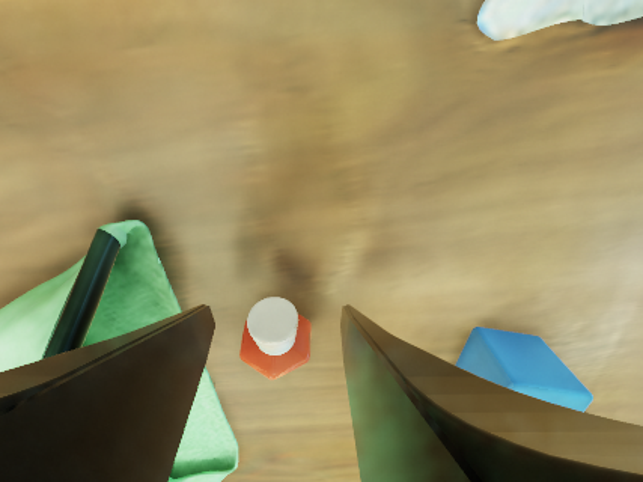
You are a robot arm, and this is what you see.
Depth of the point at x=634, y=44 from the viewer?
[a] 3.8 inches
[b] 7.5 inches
[a] 3.8 inches
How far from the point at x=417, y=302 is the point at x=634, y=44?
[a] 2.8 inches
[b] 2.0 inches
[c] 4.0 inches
[c] 4.0 inches
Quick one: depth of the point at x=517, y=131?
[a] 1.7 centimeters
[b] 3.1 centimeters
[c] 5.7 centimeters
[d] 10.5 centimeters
[d] 10.5 centimeters
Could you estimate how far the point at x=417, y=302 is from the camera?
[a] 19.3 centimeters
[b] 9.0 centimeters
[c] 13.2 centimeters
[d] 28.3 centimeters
[c] 13.2 centimeters
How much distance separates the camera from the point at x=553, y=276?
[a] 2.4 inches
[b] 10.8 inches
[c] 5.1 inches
[c] 5.1 inches
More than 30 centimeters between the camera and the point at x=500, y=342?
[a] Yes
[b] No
[b] No
